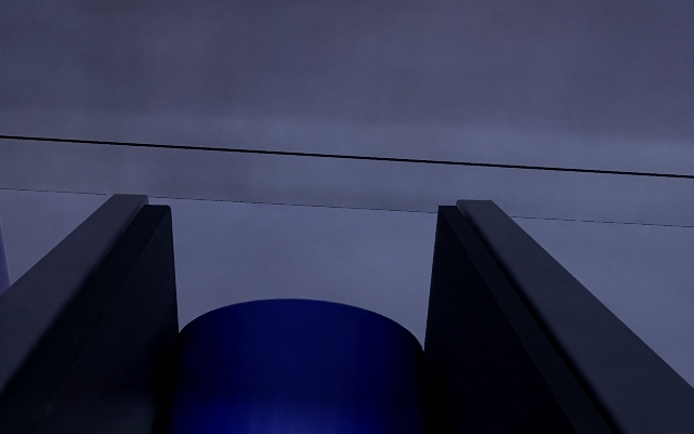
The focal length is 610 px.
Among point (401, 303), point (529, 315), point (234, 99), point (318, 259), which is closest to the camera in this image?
point (529, 315)

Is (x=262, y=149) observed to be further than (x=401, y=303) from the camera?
Yes

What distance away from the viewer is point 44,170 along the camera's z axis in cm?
40.8

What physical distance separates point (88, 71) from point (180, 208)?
0.353 feet

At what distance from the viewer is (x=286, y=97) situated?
400 mm

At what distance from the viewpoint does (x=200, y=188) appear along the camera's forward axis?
1.393ft

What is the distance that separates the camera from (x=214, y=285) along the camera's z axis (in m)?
0.336

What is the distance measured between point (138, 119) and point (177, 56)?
0.168 feet

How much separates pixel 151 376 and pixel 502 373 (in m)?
0.035

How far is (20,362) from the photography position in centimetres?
3.8

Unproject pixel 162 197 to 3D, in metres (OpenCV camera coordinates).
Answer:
(-0.132, -0.014, 0.425)

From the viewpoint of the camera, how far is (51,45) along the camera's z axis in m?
0.371

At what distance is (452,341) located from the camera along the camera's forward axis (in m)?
0.063

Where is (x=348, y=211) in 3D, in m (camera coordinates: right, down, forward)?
(0.000, -0.004, 0.435)

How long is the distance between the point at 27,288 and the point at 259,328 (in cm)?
2.2

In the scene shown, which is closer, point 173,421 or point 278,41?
point 173,421

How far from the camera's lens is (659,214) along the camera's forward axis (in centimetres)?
46.2

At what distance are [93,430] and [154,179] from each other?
395mm

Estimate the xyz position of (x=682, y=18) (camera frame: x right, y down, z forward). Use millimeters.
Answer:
(201, -120, 398)

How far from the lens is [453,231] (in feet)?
0.209

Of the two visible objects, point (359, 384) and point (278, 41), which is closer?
point (359, 384)

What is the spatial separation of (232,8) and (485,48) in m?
0.160

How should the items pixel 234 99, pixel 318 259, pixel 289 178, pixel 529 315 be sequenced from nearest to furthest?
pixel 529 315
pixel 318 259
pixel 234 99
pixel 289 178
